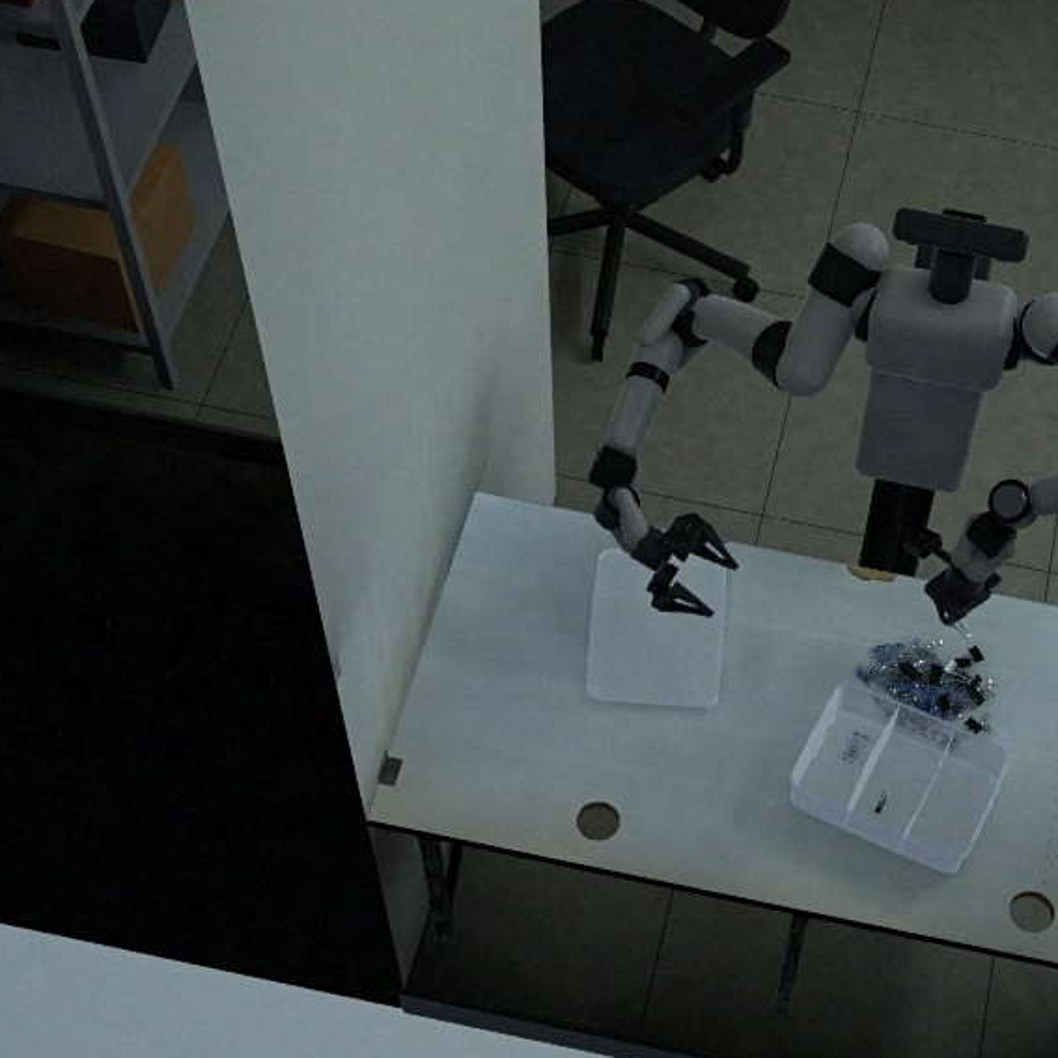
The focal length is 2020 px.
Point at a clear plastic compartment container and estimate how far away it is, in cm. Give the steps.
Location: (904, 758)
Edges: (810, 737), (986, 816)
Size in the image = √((986 − 810)² + (816 − 737)²) = 193 px
Physical size ≈ 28.7 cm
Distance from the camera = focal length × physical size / size in the image = 2020 × 28.7 / 193 = 300.4 cm
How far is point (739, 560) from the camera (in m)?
3.214
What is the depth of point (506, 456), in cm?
346.1
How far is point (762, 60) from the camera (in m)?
3.873
